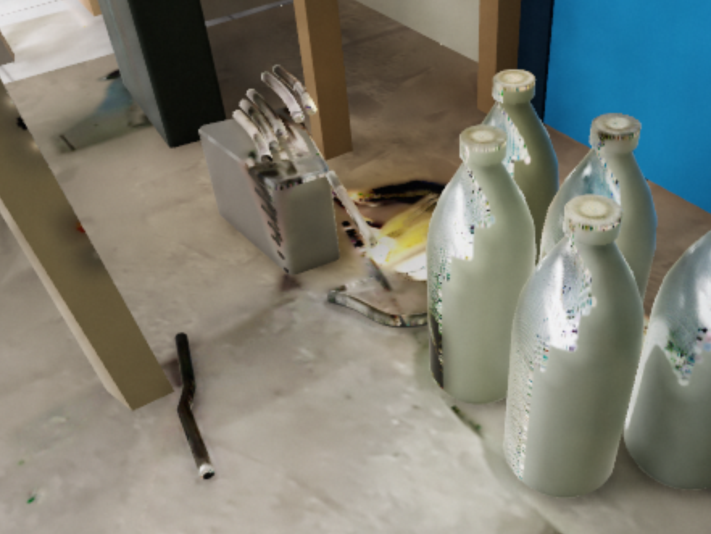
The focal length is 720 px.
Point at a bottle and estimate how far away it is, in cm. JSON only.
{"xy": [576, 318], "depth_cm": 45.5}
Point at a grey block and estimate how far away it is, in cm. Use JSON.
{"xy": [255, 194], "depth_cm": 78.8}
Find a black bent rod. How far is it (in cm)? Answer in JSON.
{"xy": [200, 458], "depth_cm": 61.2}
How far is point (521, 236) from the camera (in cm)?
54.4
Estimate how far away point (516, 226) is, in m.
0.539
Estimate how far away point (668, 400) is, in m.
0.516
